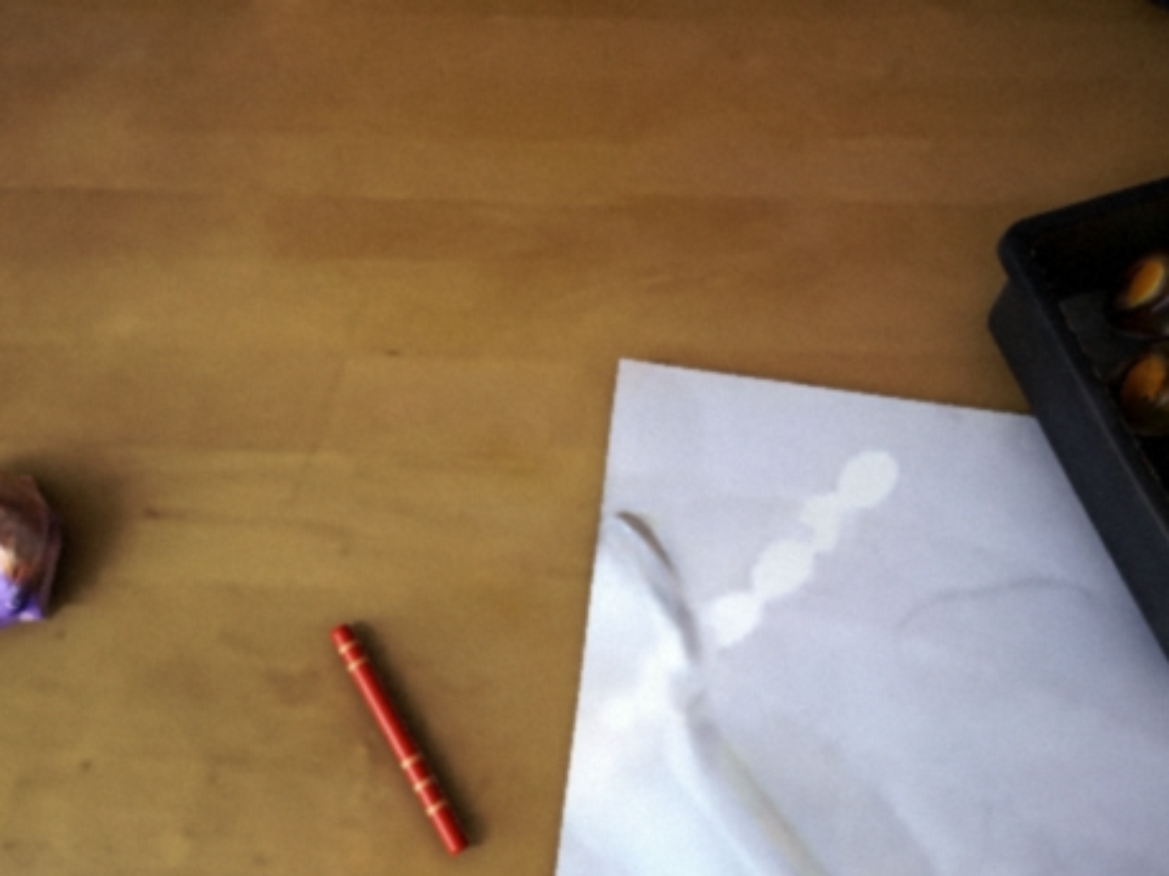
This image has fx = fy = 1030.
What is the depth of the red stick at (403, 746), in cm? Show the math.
Real size: about 8.4 cm
Edge pixels: (337, 626), (461, 850)
Size in pixels = sqrt((461 - 337)^2 + (850 - 626)^2) = 256 px
Depth = focal length * real size / size in pixels = 1030 * 8.4 / 256 = 33.8 cm
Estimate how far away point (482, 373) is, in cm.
39.9
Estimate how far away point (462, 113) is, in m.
0.44
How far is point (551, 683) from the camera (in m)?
0.36
